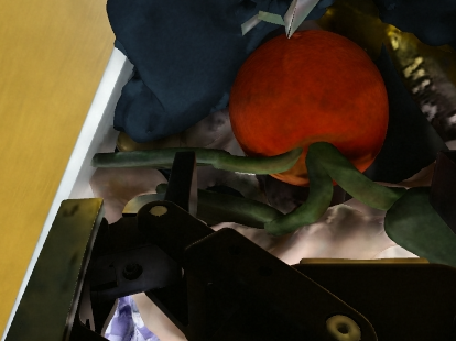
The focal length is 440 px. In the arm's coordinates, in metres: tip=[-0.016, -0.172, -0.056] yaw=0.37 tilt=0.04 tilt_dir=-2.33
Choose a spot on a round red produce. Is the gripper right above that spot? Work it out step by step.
Round red produce: pixel (324, 91)
Where the gripper would land: (303, 144)
Gap right in the picture ≈ 0.007 m
Gap up in the picture ≈ 0.023 m
Picture right, in the arm's axes = (cos(yaw), sin(yaw)) = (cos(0.37), sin(0.37)) = (0.932, 0.362)
Picture up, in the arm's axes = (-sin(yaw), cos(yaw)) = (-0.362, 0.932)
Move = gap right · picture right + gap up · picture up = 0.007 · (0.932, 0.362) + 0.023 · (-0.362, 0.932) = (-0.002, 0.024) m
Goal = tip + move = (-0.016, -0.172) + (-0.002, 0.024) = (-0.018, -0.148) m
Length of the move = √((-0.002)² + 0.024²) = 0.024 m
Lined up (within 0.02 m)? 0.024 ≥ 0.02, so no
